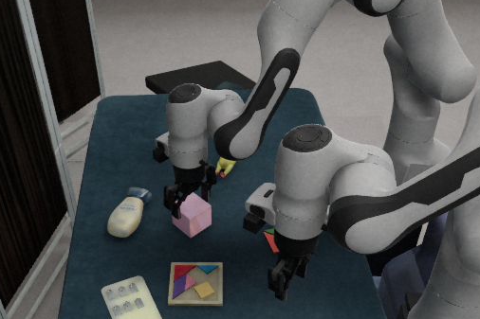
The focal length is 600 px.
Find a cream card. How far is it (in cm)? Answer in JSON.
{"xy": [130, 304], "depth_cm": 132.2}
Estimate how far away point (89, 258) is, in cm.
143.4
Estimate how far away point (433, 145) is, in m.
1.505
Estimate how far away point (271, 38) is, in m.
1.166
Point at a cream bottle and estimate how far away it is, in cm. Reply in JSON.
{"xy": [119, 221], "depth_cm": 146.9}
